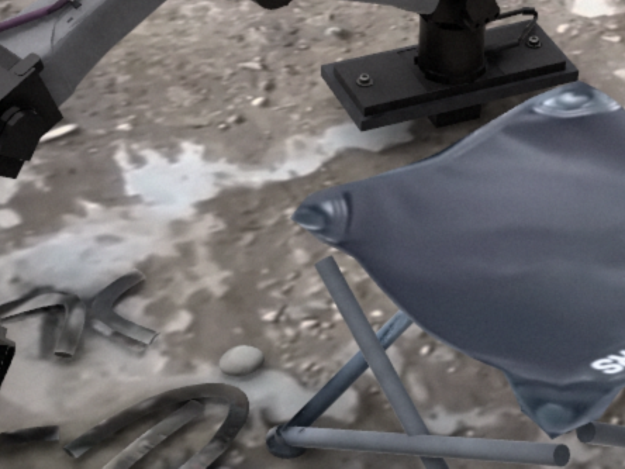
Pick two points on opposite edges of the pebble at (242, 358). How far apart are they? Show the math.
Physical span ≈ 3.6 cm
Edges: (221, 370), (260, 350)
Span in pixels = √((260 - 221)² + (370 - 350)²) = 44 px
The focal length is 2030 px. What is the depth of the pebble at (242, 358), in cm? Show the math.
Depth = focal length × physical span / span in pixels = 2030 × 3.6 / 44 = 166.1 cm
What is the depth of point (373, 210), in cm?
148.2
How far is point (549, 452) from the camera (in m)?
1.34
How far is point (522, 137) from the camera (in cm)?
157.1
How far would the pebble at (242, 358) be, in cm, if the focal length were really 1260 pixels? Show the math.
Depth = focal length × physical span / span in pixels = 1260 × 3.6 / 44 = 103.1 cm
